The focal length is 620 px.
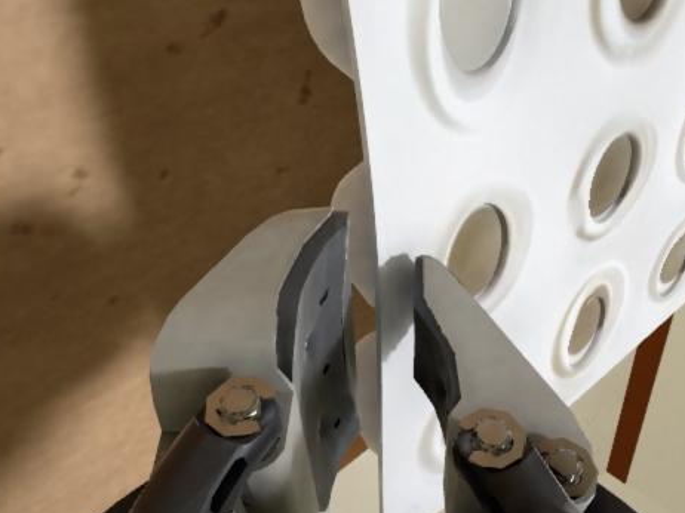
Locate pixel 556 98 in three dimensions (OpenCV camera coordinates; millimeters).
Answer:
(49, -36, 138)

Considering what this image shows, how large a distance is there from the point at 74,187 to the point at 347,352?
3.25 inches

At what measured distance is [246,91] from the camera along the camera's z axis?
17.5 cm

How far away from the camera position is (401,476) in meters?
0.159

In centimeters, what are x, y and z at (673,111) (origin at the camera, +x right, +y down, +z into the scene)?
(9.7, -4.2, 17.6)

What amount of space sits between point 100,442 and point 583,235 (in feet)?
0.504

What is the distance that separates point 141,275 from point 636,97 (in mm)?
142

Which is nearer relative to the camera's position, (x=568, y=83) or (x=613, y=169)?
(x=568, y=83)

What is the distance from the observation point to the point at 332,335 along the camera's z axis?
0.109m

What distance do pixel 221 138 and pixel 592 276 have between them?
0.116 m

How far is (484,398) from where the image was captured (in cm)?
9.2

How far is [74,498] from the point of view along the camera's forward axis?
19.4 cm

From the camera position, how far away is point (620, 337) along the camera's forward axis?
0.218 meters

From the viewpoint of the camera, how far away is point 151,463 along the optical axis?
20.8cm

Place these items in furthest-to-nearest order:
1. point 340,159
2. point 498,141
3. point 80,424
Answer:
point 340,159
point 80,424
point 498,141

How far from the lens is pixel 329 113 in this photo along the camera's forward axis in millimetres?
196

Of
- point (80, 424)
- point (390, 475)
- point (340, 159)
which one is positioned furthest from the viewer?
point (340, 159)

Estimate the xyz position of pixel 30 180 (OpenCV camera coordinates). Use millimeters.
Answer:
(-72, -18, 149)

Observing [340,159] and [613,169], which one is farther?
[340,159]

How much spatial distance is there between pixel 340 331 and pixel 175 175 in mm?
83

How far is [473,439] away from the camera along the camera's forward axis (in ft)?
0.260

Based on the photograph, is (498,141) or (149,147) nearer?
(498,141)

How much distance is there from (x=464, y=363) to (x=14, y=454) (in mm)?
138
